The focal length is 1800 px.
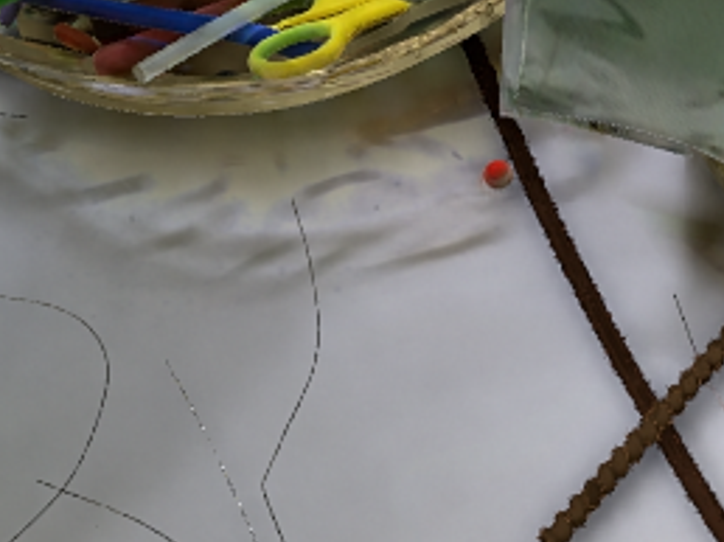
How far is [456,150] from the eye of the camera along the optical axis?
0.69m

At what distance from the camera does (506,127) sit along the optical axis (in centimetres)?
69.0

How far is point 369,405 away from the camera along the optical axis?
62.7cm

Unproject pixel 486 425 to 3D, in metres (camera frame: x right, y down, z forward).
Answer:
(0.043, 0.053, 0.619)

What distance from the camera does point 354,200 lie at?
0.68 m

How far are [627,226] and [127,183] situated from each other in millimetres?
189

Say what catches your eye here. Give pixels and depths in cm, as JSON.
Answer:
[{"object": "long brown pipe cleaner", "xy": [579, 279], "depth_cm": 64.5}]

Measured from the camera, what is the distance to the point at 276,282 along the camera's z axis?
0.66 meters

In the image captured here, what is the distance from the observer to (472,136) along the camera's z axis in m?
0.70

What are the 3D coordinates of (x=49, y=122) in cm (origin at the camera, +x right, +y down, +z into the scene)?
(-12.0, -5.7, 71.3)

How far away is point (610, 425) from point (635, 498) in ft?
0.10

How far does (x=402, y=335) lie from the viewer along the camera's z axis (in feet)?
2.11

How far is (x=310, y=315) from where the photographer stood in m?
0.65
